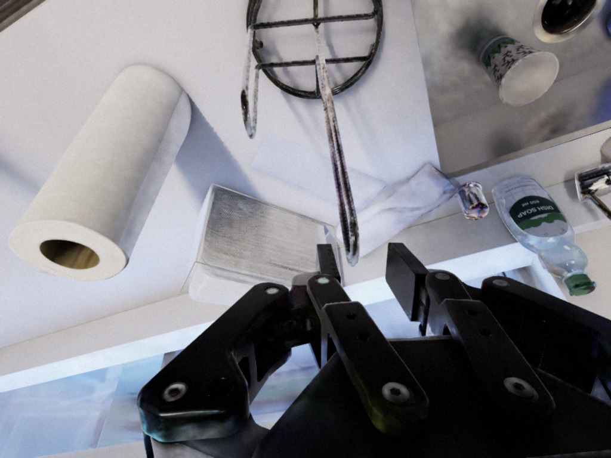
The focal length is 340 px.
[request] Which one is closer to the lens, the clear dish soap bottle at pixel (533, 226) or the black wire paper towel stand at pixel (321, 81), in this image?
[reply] black wire paper towel stand
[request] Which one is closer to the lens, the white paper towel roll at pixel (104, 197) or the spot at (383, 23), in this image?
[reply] white paper towel roll at pixel (104, 197)
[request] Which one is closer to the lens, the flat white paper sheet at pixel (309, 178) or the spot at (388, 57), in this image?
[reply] spot at (388, 57)
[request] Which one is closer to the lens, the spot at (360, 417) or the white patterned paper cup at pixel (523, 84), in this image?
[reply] spot at (360, 417)
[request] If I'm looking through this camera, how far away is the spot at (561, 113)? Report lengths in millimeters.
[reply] 605
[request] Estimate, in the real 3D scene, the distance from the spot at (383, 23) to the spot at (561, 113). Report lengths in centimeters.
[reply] 41.3
